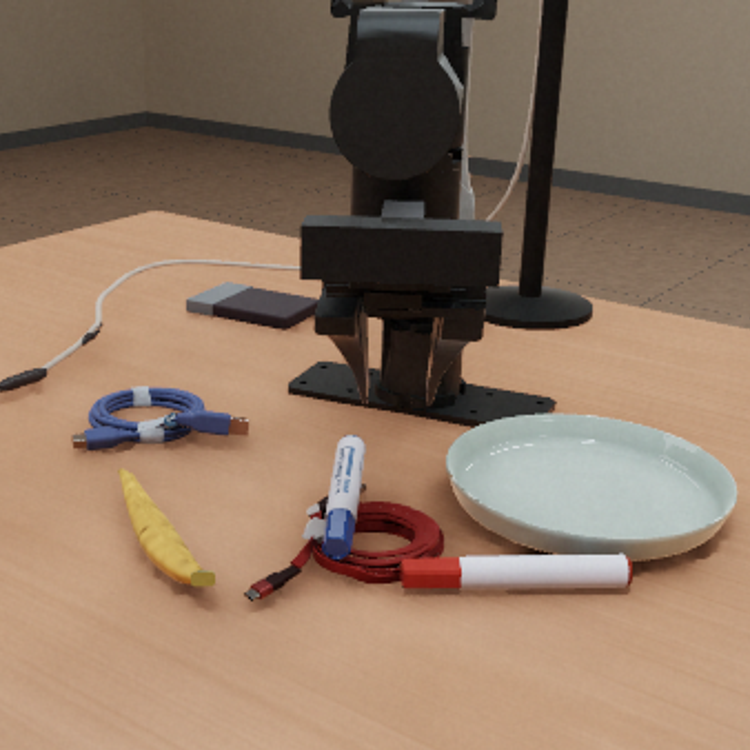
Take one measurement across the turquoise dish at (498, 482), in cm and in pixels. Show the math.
Real span ≈ 17.7 cm
Opposite edges: (448, 474), (736, 498)
Span in pixels = √((736 − 448)² + (498 − 474)²) = 289 px
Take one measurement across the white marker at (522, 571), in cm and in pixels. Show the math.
Real span ≈ 9.4 cm
Opposite edges: (461, 573), (632, 570)
Span in pixels = √((632 − 461)² + (573 − 570)²) = 171 px
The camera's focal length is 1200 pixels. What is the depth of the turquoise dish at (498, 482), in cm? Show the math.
Depth = focal length × real span ÷ span in pixels = 1200 × 17.7 ÷ 289 = 73.5 cm
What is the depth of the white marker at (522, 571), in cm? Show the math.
Depth = focal length × real span ÷ span in pixels = 1200 × 9.4 ÷ 171 = 66.0 cm
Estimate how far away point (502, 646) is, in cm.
61.4
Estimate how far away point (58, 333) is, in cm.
106.5
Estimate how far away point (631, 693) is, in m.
0.578
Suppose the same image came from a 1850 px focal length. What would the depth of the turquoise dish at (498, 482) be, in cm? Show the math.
Depth = focal length × real span ÷ span in pixels = 1850 × 17.7 ÷ 289 = 113.3 cm
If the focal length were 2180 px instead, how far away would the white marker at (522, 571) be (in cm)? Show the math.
Depth = focal length × real span ÷ span in pixels = 2180 × 9.4 ÷ 171 = 119.8 cm
